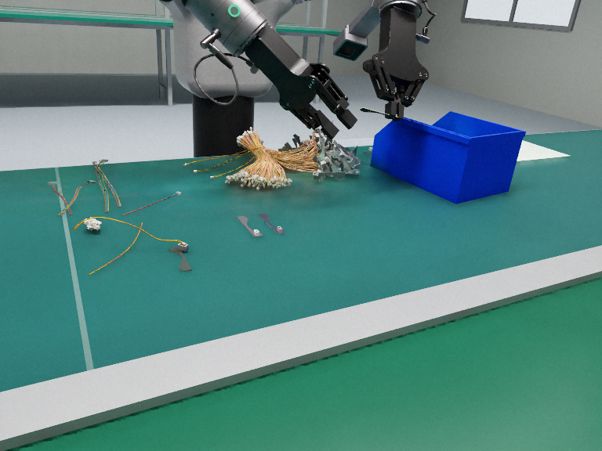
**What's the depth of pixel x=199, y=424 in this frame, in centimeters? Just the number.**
29.5

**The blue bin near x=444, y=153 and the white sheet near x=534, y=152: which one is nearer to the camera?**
blue bin

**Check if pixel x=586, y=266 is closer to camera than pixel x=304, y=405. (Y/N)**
N

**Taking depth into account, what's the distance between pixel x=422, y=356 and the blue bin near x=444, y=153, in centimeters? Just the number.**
37.9

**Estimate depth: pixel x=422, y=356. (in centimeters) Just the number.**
36.9

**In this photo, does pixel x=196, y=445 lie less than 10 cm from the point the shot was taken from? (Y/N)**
N

